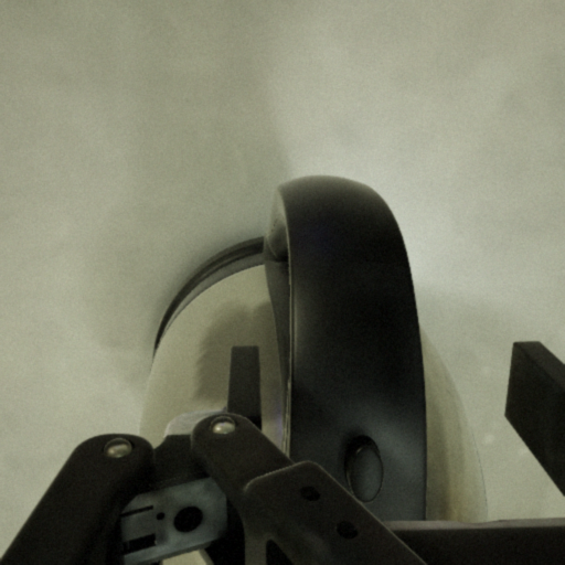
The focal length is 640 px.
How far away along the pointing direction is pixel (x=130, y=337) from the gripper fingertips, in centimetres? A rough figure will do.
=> 20 centimetres
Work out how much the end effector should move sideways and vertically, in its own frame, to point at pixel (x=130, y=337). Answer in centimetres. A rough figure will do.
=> 11 centimetres left, 8 centimetres down
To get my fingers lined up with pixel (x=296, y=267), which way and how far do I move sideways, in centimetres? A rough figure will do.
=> 2 centimetres left
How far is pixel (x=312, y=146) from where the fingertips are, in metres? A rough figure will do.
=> 0.21 metres
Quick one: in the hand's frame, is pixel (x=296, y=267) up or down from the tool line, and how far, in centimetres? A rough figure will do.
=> 3 centimetres up
